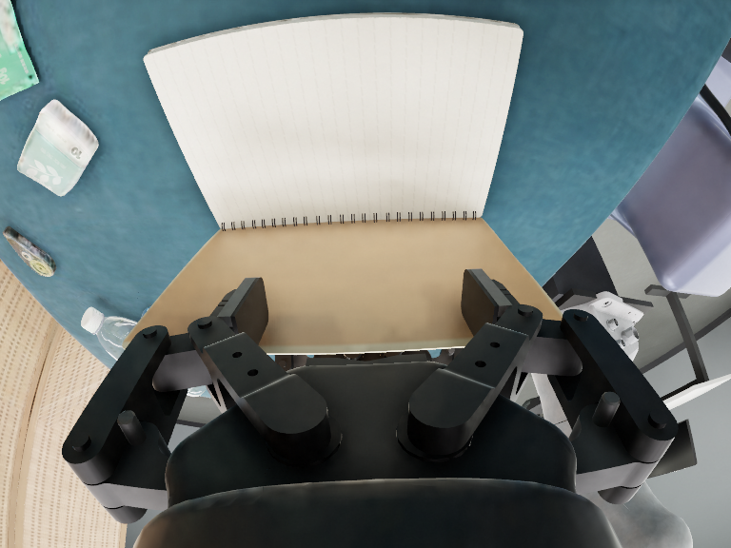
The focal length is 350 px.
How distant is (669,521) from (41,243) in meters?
0.737

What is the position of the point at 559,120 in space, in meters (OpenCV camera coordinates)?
(0.130, -0.103, 0.194)

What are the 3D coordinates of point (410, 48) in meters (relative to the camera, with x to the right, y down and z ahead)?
(0.024, -0.118, 0.155)

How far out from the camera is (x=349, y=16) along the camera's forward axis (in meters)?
0.143

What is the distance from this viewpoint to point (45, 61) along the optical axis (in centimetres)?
13.0

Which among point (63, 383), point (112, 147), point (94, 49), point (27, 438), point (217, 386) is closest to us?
point (217, 386)

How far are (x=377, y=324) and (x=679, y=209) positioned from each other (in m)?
0.435

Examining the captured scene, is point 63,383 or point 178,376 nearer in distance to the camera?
point 178,376

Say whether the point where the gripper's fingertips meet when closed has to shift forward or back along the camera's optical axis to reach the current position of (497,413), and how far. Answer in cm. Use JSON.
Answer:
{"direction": "back", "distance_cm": 8.8}

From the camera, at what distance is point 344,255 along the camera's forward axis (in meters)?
0.211

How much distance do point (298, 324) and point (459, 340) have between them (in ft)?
0.227

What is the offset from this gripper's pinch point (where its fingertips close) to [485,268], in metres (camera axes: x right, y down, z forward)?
(0.068, -0.009, 0.036)

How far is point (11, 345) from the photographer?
20.81 inches

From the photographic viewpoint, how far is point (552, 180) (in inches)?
9.34

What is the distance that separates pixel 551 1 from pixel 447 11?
0.199 feet

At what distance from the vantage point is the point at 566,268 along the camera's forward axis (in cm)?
41.3

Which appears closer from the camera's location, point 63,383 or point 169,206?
point 169,206

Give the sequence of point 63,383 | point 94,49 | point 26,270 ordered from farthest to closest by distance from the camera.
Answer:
point 63,383 → point 26,270 → point 94,49

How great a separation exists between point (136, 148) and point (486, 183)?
254mm

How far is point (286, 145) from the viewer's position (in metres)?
0.205

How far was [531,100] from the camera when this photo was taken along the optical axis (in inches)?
7.25

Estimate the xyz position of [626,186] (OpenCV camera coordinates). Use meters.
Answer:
(0.226, -0.075, 0.236)

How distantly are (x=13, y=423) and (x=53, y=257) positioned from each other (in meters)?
0.692

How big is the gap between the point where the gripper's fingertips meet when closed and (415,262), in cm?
5.6

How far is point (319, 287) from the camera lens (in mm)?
178

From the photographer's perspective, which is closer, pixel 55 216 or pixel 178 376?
pixel 178 376

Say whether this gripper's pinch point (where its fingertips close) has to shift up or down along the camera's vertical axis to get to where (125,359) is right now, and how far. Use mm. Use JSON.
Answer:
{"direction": "down", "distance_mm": 18}
